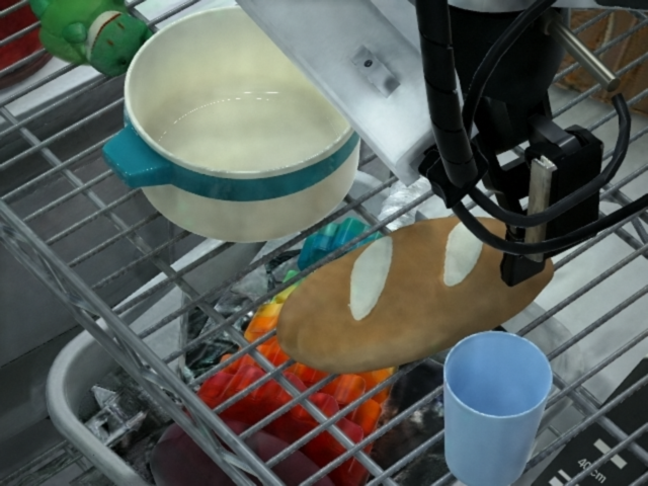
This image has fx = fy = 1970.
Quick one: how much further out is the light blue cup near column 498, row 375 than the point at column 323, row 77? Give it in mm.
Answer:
Something like 144mm.
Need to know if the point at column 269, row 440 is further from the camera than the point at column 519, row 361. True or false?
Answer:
true
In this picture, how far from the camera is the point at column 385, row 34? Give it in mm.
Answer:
Somewhere near 769mm.
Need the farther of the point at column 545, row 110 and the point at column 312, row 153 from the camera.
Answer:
The point at column 312, row 153 is further away.
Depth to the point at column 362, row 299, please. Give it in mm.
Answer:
Roughly 930mm from the viewpoint.
